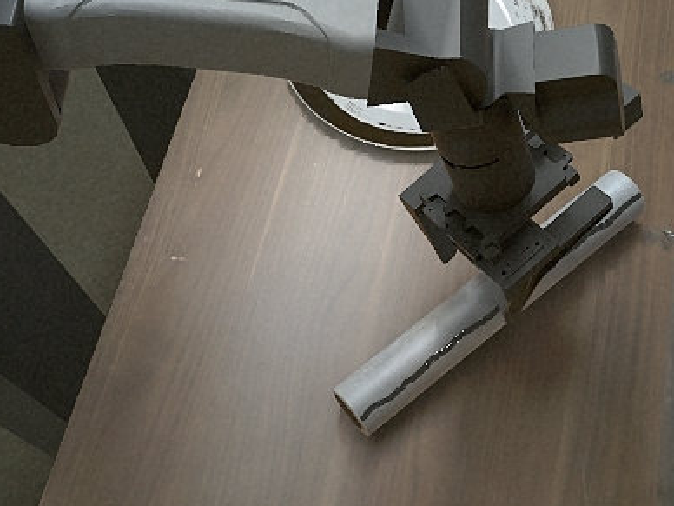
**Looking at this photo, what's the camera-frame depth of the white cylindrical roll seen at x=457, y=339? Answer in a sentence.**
The camera is 71.9 cm from the white cylindrical roll seen at x=457, y=339.

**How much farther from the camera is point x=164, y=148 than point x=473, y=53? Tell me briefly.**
Approximately 104.5 cm.

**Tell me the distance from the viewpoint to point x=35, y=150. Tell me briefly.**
Estimated at 189.1 cm.

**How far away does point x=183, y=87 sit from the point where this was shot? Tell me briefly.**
133.5 cm.

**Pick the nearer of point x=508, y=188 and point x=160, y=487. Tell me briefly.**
Point x=508, y=188 is closest.

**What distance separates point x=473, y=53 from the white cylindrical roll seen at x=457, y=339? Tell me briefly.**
Around 29.6 cm, point to point.

